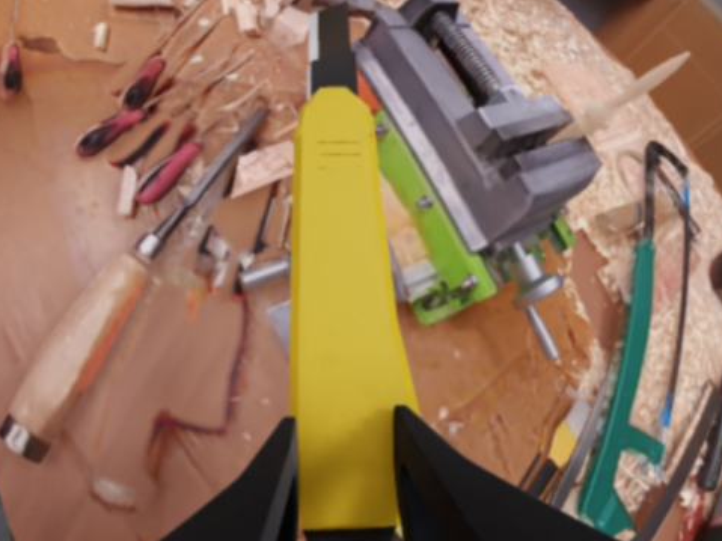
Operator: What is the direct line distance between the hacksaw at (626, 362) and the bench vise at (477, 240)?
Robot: 19.0 cm
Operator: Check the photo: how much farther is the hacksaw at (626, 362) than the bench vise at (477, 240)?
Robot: 7.4 cm
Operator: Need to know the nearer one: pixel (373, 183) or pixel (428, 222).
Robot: pixel (373, 183)
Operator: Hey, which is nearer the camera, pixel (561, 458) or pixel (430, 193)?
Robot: pixel (430, 193)
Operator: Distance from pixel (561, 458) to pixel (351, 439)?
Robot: 25.0 cm
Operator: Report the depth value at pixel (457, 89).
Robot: 23.8 cm
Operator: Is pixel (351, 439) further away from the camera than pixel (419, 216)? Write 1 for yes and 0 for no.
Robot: 0
